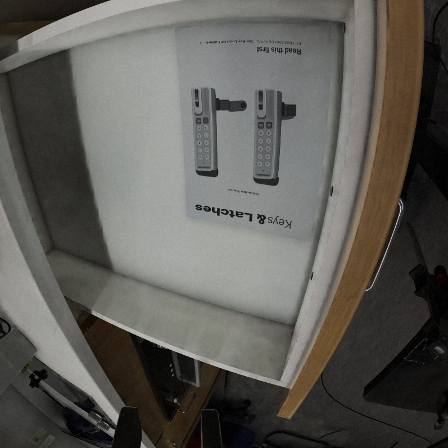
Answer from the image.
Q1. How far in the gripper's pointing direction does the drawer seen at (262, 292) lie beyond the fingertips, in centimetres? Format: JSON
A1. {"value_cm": 25.2}

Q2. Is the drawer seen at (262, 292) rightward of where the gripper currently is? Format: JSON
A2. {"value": true}

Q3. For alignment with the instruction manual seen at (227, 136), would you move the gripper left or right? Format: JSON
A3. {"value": "right"}

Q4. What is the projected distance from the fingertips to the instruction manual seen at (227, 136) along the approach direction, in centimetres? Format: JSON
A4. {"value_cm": 20.3}

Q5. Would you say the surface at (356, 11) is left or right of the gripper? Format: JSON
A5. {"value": "right"}

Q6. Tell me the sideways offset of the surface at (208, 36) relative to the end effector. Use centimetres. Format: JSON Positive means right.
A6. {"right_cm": 2.4}

